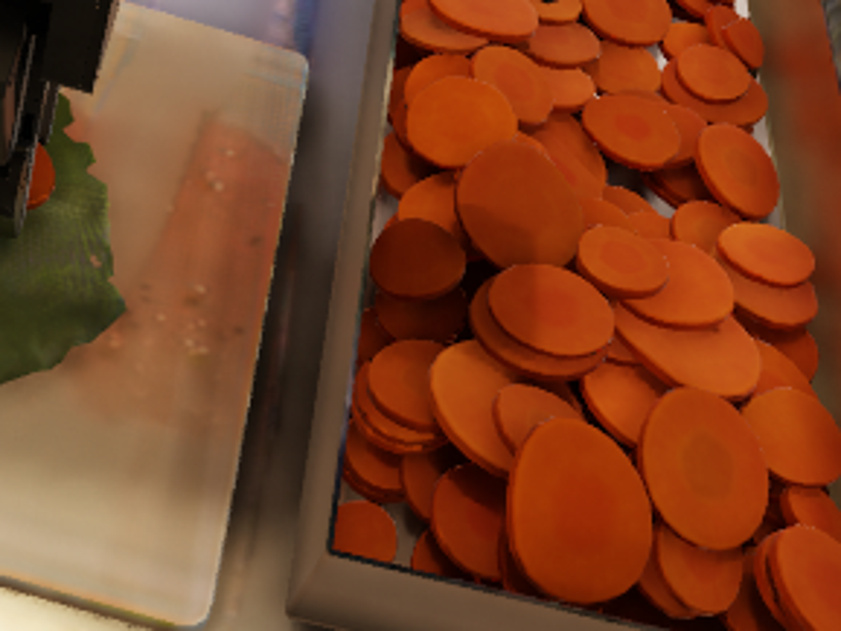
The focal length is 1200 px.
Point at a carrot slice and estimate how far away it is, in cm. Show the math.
Pixel: (696, 364)
Edge pixels: (619, 341), (761, 366)
Size in the image = sqrt((761 - 619)**2 + (366 - 341)**2) = 144 px
Actual size ~ 4.4 cm
Distance from the camera = focal length * actual size / size in the image = 1200 * 4.4 / 144 = 36.7 cm
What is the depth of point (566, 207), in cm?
39.4
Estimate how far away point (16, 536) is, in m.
0.32
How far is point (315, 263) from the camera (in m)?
0.40
